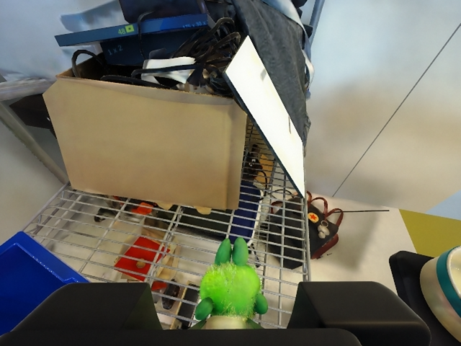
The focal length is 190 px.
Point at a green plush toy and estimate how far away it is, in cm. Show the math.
Location: (231, 289)
Endpoints: (200, 284), (261, 282)
Size in pixels = √((261 - 200)² + (284 - 282)²) = 61 px
Actual size ≈ 4.3 cm
Distance from the camera = focal length · actual size / size in pixels = 190 · 4.3 / 61 = 13.4 cm
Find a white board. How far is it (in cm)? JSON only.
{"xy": [249, 93], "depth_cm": 31.5}
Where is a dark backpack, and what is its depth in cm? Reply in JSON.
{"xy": [316, 224], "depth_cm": 101.9}
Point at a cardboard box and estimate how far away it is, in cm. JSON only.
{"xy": [105, 147], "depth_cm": 37.7}
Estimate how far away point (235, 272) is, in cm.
13.1
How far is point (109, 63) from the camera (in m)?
0.382
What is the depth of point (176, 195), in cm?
39.8
